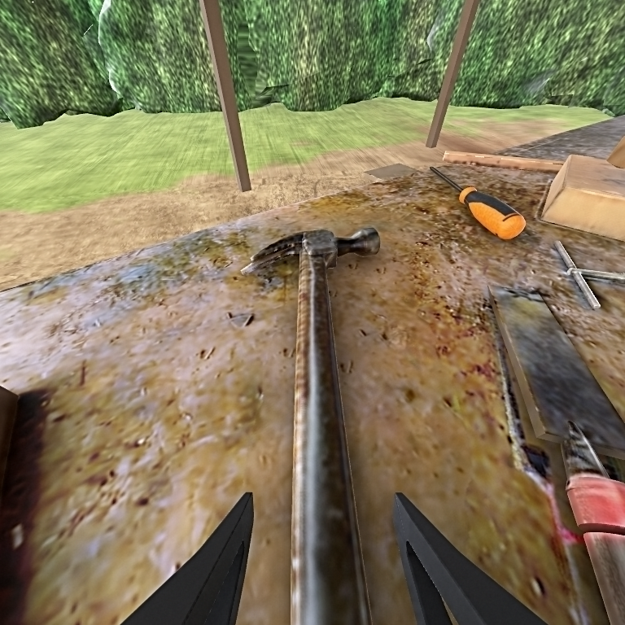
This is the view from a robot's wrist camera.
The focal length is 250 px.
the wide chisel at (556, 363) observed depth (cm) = 17.1
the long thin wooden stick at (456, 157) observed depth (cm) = 47.6
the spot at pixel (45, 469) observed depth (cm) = 14.1
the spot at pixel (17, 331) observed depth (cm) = 20.8
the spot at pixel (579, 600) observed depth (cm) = 10.7
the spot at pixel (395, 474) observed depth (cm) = 13.8
